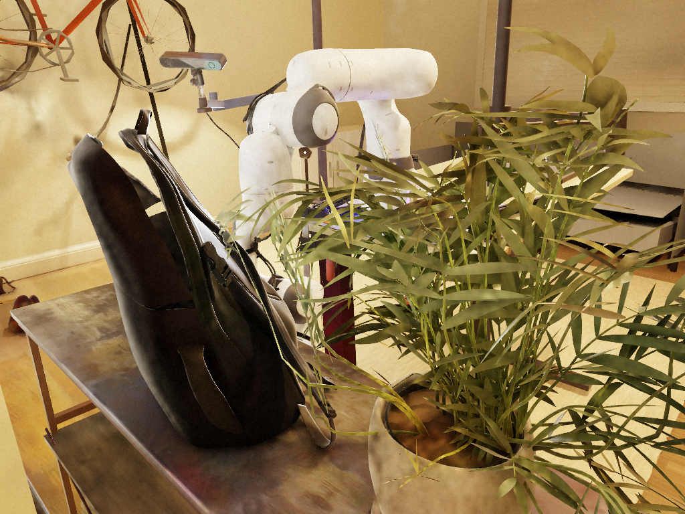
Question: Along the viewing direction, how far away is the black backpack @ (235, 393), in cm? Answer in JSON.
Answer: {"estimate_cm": 67}

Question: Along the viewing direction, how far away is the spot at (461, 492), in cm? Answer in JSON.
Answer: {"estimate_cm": 42}

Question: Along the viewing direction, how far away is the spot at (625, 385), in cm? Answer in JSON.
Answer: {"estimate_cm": 212}

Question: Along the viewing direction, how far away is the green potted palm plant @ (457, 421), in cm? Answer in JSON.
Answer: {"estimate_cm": 49}

